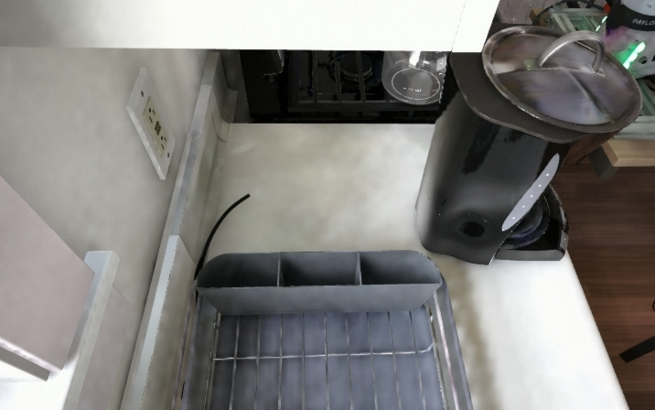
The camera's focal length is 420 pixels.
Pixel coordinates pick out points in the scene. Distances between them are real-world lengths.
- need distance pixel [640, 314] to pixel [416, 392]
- 1502mm
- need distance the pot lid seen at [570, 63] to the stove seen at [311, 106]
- 494mm
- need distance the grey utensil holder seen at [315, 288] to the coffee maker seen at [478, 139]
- 261mm
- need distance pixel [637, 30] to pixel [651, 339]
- 992mm
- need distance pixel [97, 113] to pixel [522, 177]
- 482mm
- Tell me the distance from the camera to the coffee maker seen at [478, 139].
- 491mm
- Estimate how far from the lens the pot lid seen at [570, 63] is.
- 497mm
